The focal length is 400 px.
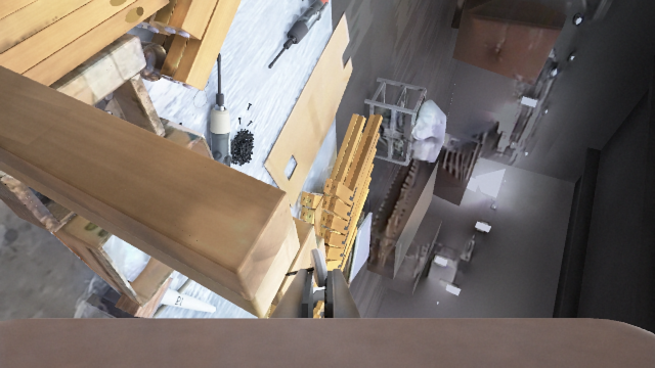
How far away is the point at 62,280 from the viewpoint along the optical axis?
1567 mm

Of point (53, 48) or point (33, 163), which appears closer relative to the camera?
point (33, 163)

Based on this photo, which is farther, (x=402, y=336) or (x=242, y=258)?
(x=242, y=258)

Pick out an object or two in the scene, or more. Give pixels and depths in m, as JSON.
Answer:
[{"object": "flat light-tan panel", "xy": [301, 128], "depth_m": 1.316}, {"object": "small white disc", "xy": [319, 274], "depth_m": 0.167}, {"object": "grey screwdriver", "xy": [223, 131], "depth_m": 0.872}]

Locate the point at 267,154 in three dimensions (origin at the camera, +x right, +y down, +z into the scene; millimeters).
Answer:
(-176, -86, 1176)

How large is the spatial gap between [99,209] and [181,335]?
0.168m

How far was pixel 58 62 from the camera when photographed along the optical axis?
0.461 m

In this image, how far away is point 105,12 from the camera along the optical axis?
0.498 m

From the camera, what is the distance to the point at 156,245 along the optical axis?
197 mm

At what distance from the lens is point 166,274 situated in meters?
0.701

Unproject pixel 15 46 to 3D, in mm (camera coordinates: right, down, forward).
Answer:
(-324, -143, 415)

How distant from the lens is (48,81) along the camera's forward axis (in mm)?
456

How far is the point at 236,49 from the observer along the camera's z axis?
891 mm

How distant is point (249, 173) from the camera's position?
1109 mm

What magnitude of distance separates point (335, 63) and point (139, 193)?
130.2 cm

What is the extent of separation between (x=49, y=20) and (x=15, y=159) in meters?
0.299

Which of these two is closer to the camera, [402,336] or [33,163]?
[402,336]

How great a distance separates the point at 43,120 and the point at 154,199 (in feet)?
0.355
